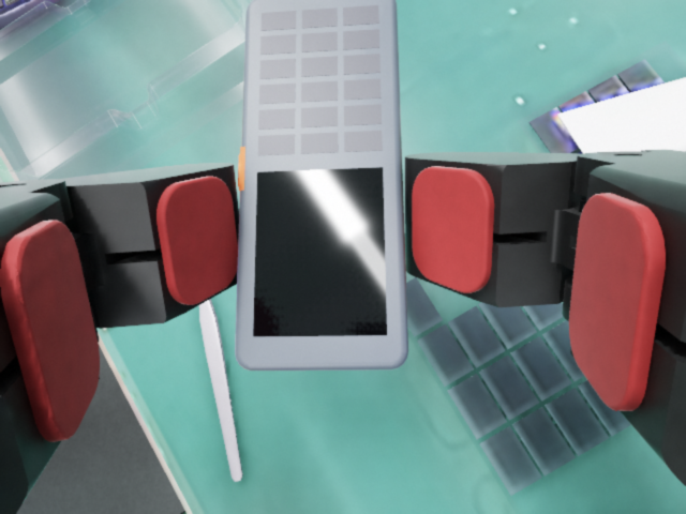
Q: If you measured from the camera, would the surface at x=39, y=444 or the surface at x=441, y=220 be closer?
A: surface at x=39, y=444
Q: Tell me the distance between the surface at x=441, y=220 and the surface at x=424, y=301. Report lengths in centimeters. Digits only.
A: 11.5
Q: what is distance of the surface at x=684, y=92 to the camera
Report lengths in centimeters. Digits only.
A: 24.2
Q: Give the 3D distance separating the surface at x=666, y=440 and the surface at x=178, y=373. Report lengths in centimeters. Digits only.
A: 23.3
Q: If I'm looking through this camera, how far away is the surface at x=326, y=35? Report lengths in centimeters. Digits only.
A: 15.7
Q: Not the pixel distance, the real one: how far is the surface at x=39, y=444 from the surface at x=684, y=92? Report lengths in centimeters. Digits only.
A: 30.3
